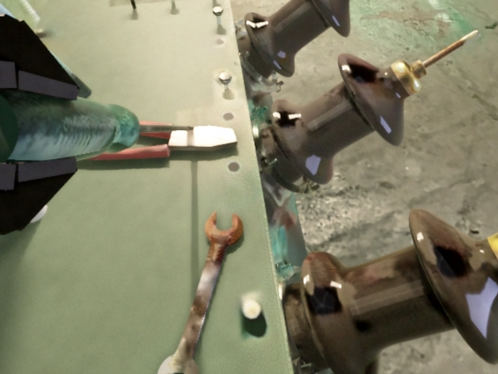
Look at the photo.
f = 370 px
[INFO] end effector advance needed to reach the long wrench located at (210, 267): 217 millimetres
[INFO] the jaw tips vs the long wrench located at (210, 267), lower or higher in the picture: higher
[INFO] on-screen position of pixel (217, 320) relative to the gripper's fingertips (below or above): below
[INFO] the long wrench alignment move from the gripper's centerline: right by 35 millimetres, down by 136 millimetres
